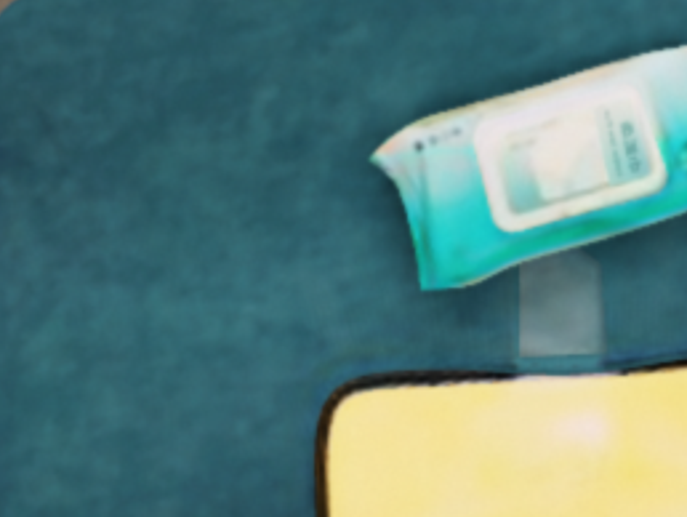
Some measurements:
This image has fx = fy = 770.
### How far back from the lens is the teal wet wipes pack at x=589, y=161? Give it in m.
0.419 m

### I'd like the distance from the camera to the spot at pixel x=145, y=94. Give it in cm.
51.1 cm

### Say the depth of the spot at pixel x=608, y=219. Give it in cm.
42.4 cm

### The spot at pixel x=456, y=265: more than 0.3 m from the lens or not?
yes

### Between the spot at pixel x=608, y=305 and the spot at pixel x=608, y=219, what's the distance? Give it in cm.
6.6 cm

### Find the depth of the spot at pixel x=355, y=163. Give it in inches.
19.3 in

